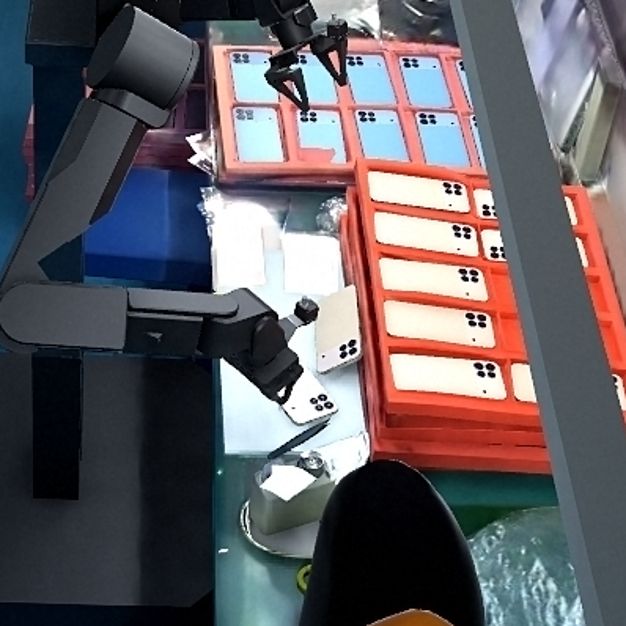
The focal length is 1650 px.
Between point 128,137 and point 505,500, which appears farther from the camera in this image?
point 505,500

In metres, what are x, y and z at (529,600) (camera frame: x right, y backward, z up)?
(0.291, -2.232, -0.387)

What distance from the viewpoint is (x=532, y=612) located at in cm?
222.1

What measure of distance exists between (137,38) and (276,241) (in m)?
0.72

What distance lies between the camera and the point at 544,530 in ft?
7.70

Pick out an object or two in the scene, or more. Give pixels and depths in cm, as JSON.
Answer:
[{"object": "white phone", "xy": [434, 189], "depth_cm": 271.3}, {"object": "red tray", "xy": [299, 164], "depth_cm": 285.0}]

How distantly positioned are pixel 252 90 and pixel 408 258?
2.005 ft

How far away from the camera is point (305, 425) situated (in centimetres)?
245.4

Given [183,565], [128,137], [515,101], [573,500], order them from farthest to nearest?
1. [183,565]
2. [128,137]
3. [515,101]
4. [573,500]

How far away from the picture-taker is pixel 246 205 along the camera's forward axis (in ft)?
9.30

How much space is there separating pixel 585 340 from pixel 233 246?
1.53 meters

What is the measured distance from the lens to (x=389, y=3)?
332.3 cm

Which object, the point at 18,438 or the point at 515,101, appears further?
the point at 18,438

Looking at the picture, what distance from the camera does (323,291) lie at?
8.783 ft

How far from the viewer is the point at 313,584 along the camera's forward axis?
1.97m

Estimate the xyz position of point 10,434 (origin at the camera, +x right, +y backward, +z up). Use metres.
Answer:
(-0.557, -3.025, -0.224)

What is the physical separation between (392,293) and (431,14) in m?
0.97

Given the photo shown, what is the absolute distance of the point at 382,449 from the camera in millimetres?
2347
